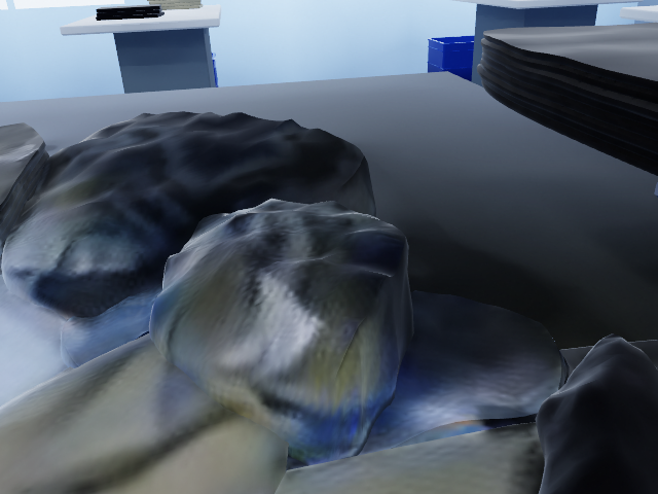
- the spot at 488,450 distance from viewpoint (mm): 238
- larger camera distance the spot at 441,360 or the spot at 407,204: spot at 407,204
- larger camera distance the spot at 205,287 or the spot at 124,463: spot at 205,287
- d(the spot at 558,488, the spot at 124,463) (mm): 176
